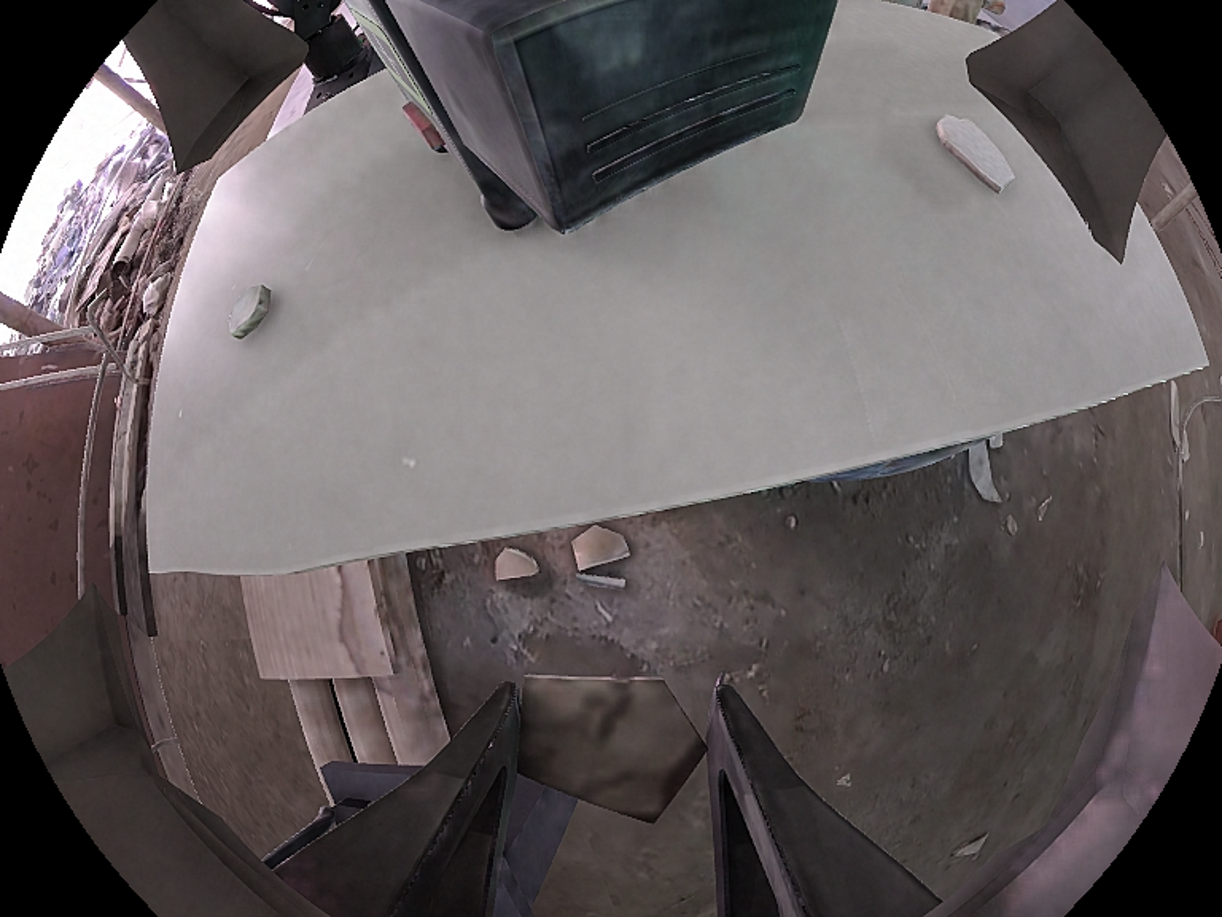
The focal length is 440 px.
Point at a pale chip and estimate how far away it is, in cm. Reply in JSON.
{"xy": [242, 322], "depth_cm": 13.7}
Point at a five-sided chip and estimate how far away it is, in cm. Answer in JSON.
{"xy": [624, 747], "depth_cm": 8.5}
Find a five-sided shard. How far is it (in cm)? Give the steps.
Position in the image: (587, 548)
Opposite edges: (574, 551), (623, 537)
Size in the image = sqrt((623 - 574)^2 + (551 - 537)^2) = 51 px
True size ≈ 5.6 cm
Distance from the camera = focal length * true size / size in the image = 440 * 5.6 / 51 = 48.3 cm
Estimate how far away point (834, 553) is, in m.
0.45
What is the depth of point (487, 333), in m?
0.12
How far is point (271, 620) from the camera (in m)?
0.43
